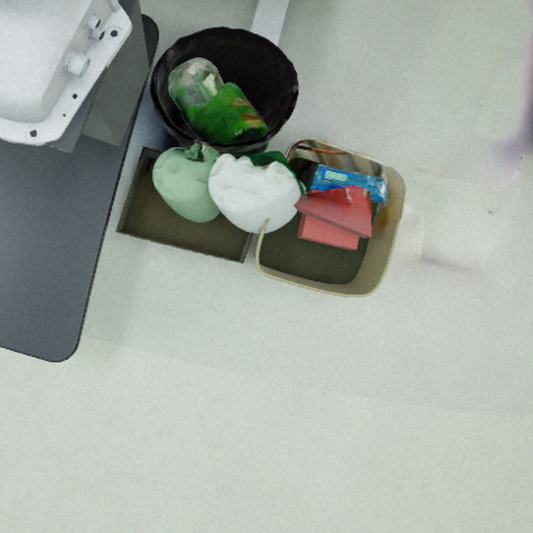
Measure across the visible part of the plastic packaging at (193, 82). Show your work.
Physical size ≈ 10.3 cm
Edge pixels: (169, 95), (217, 71)
Size in pixels = sqrt((217 - 169)^2 + (95 - 71)^2) = 54 px
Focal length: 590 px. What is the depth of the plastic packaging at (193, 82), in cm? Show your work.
Depth = focal length * physical size / size in pixels = 590 * 10.3 / 54 = 112.5 cm
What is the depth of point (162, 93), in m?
1.124
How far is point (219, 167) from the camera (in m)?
1.007
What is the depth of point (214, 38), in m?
1.085
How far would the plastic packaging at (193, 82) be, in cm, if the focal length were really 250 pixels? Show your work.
Depth = focal length * physical size / size in pixels = 250 * 10.3 / 54 = 47.7 cm
